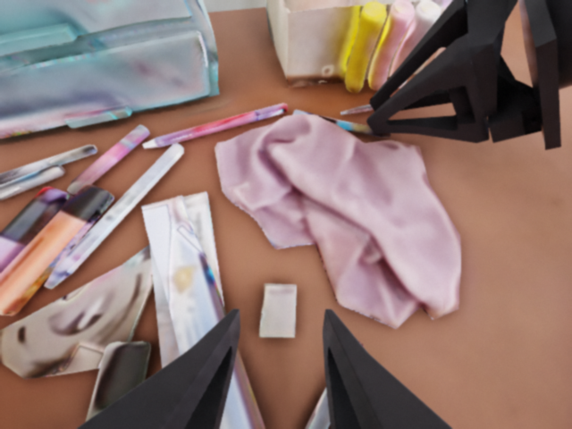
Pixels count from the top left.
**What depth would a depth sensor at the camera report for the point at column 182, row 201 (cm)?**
18.1

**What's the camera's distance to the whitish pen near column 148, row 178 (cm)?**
18.8

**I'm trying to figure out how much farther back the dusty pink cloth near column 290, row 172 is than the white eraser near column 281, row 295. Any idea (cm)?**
3.7

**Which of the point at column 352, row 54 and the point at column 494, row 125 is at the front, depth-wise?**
point at column 494, row 125

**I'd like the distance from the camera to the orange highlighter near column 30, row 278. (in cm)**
15.3

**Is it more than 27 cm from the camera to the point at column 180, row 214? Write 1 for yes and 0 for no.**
0

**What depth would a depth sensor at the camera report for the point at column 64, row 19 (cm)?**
15.5

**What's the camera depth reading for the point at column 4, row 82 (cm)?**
17.5

